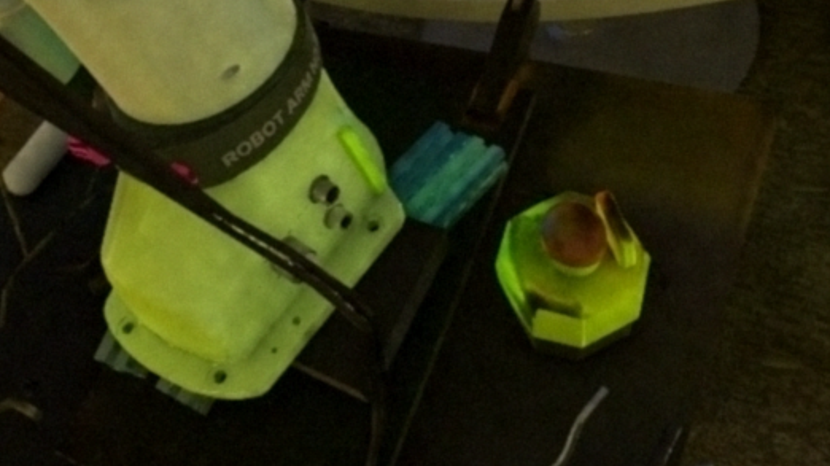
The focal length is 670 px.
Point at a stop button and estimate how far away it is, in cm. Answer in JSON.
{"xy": [592, 256], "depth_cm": 35.9}
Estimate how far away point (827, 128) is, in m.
1.249
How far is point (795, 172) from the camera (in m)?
1.221
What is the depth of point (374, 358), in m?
0.361
